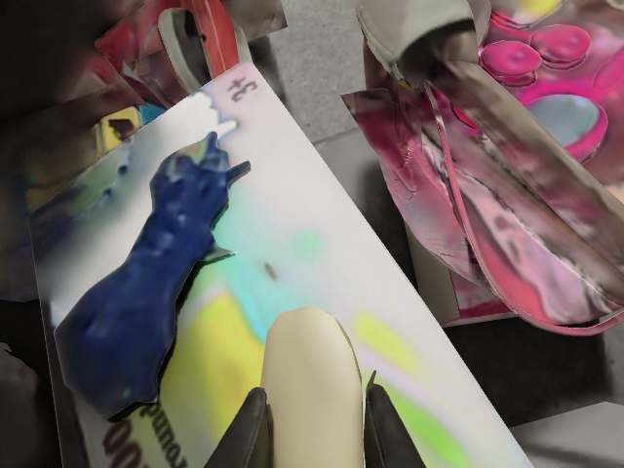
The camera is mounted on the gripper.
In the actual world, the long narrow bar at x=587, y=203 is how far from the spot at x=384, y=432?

15.6 cm.

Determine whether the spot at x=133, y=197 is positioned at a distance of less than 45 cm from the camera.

Yes.

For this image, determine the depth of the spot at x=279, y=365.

10.5 cm.

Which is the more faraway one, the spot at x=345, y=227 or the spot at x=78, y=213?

The spot at x=78, y=213.

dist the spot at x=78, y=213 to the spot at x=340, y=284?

16.6 cm.

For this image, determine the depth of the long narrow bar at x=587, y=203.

17.3 cm.

